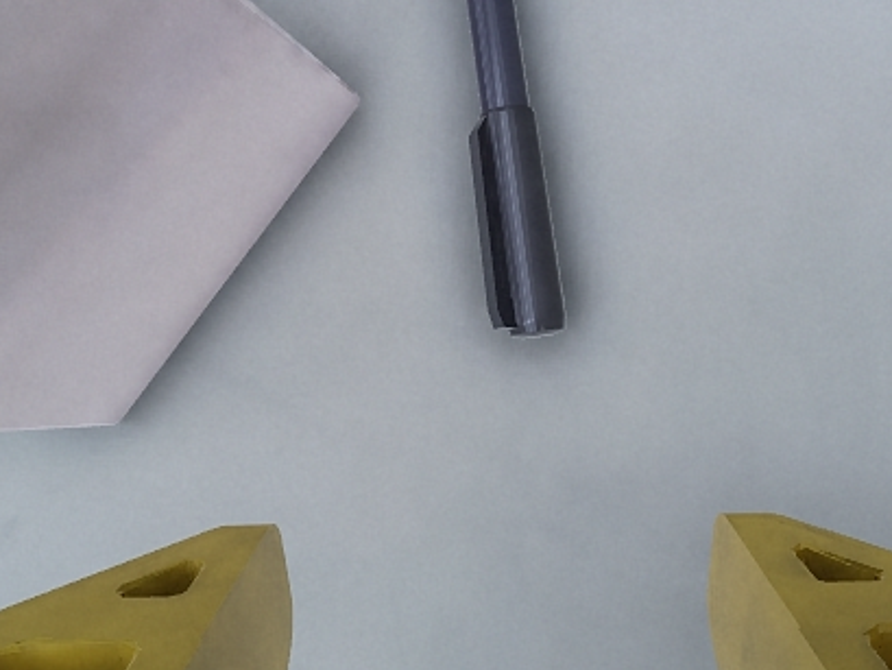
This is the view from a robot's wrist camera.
[request] Side offset from my fingertips to the spot at column 306, row 352 in centimetres? Roughly is fine.
[reply] left: 3 cm
[request] What's the z-distance of the dark grey pen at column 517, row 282 from the camera in centimetres? Roughly is fine.
[reply] 17 cm
[request] Could you tell me the side and height adjustment to line the gripper up with the spot at column 794, row 136 in centimetres? Roughly is fine.
[reply] right: 5 cm / up: 0 cm
[request] Project the fingertip-to-spot at column 794, row 136 vector onto the approach axis: how long is it in centimetres? Roughly is fine.
[reply] 9 cm
[request] how far is the spot at column 306, row 352 in front of gripper along the direction its pointing
Report lengths in centimetres. Roughly is fine.
[reply] 9 cm
